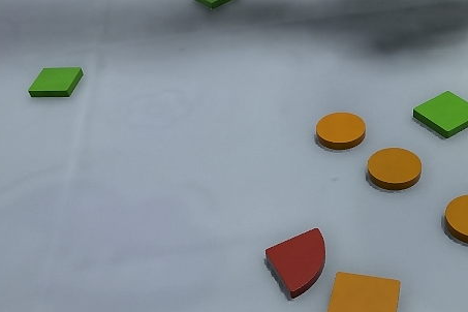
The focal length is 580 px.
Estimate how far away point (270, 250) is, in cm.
24.4
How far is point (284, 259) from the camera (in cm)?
24.0
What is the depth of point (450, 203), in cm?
25.4
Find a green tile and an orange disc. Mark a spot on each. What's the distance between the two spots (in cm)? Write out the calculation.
Green tile: at (448, 123), depth ≈ 29.2 cm
Orange disc: at (405, 175), depth ≈ 26.9 cm
Offset across the image ≈ 3.9 cm
Depth offset = 29.2 - 26.9 = 2.3 cm
Straight-line distance = sqrt(offset across the image^2 + depth offset^2) = sqrt(3.9^2 + 2.3^2) = 4.5 cm
